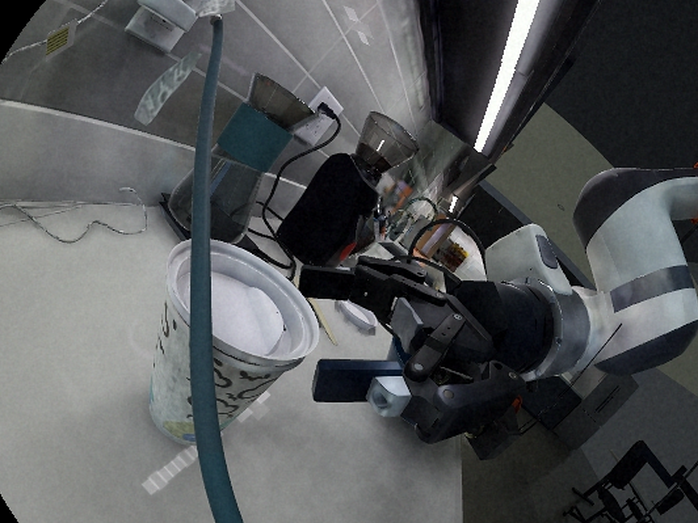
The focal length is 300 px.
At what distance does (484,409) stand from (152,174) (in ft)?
1.483

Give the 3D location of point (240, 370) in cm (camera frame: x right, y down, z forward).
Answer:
(-4.9, 4.8, 12.1)

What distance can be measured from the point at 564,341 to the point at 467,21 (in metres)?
0.655

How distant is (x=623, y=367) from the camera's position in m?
0.154

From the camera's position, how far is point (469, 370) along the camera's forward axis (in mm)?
152

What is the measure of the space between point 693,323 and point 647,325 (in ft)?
0.146

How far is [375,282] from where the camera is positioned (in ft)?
0.669

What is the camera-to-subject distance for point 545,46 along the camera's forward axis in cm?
36.2

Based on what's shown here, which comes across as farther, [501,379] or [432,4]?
[432,4]

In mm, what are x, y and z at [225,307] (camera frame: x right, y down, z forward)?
(-68, 24, 153)

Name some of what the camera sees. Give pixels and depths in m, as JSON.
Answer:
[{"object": "glass coffee maker", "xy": [251, 142], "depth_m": 0.338}, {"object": "black coffee grinder", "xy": [333, 198], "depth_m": 0.576}, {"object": "dark teal cable", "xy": [207, 400], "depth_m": 0.078}, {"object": "white charger", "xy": [179, 9], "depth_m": 0.180}]

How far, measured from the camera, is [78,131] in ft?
0.677

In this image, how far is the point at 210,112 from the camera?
139 millimetres

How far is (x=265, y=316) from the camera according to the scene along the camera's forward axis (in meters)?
0.165

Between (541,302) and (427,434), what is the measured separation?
0.431 feet

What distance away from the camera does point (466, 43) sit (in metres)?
0.540

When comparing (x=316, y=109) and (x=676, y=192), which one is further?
(x=316, y=109)
